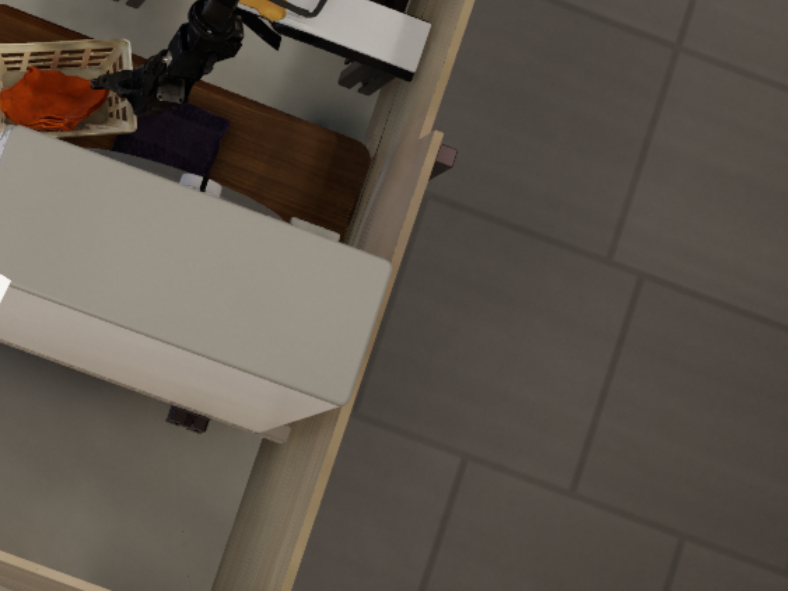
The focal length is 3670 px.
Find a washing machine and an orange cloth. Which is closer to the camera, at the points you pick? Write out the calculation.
Washing machine: pixel (223, 283), depth ≈ 337.1 cm
Orange cloth: pixel (23, 107), depth ≈ 379.0 cm
Depths: 337.1 < 379.0
Closer: washing machine
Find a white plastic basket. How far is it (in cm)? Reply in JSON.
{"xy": [121, 45], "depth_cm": 379.1}
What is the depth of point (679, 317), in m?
4.817
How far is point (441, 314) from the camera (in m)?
4.774
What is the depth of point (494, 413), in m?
4.762
